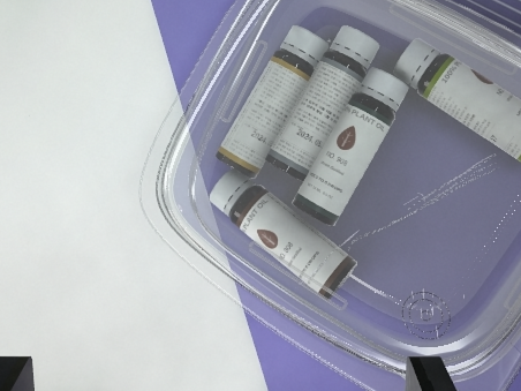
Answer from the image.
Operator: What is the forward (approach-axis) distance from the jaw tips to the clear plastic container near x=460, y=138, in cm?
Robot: 13.4
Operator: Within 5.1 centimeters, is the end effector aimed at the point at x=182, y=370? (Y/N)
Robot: N
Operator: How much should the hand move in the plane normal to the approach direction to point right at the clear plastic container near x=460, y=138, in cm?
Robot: right 9.4, up 2.4
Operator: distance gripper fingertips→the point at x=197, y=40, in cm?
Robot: 25.0
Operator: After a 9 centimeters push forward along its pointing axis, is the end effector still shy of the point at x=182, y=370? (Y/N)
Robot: Y
